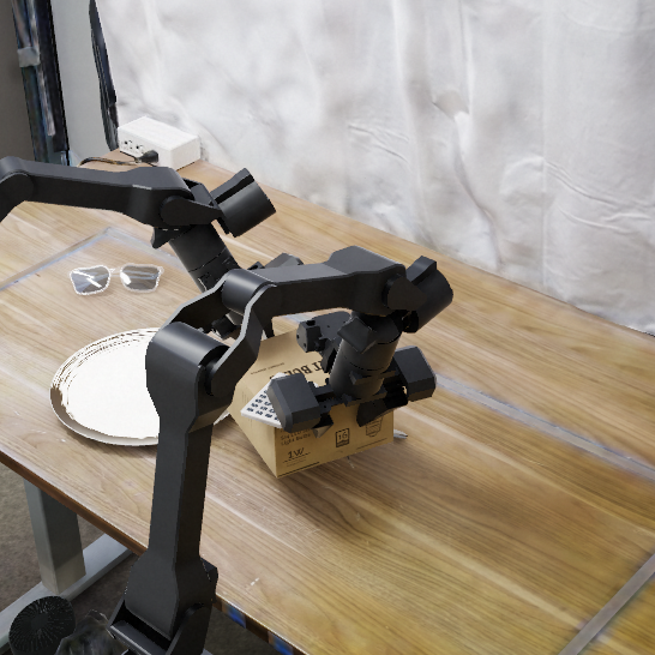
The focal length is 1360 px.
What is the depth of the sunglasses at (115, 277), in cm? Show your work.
Actual span ≈ 13.2 cm
Opposite edges: (70, 280), (159, 276)
Apparent span = sqrt((159 - 70)^2 + (280 - 276)^2) = 89 px
Depth = focal length * actual span / apparent span = 1360 * 13.2 / 89 = 201.7 cm
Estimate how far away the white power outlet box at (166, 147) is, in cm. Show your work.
Actual span ≈ 15.5 cm
Opposite edges: (117, 128), (197, 159)
Apparent span = sqrt((197 - 117)^2 + (159 - 128)^2) = 86 px
Depth = focal length * actual span / apparent span = 1360 * 15.5 / 86 = 245.1 cm
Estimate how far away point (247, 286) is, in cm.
124.2
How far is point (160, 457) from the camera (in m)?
1.27
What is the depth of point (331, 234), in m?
2.14
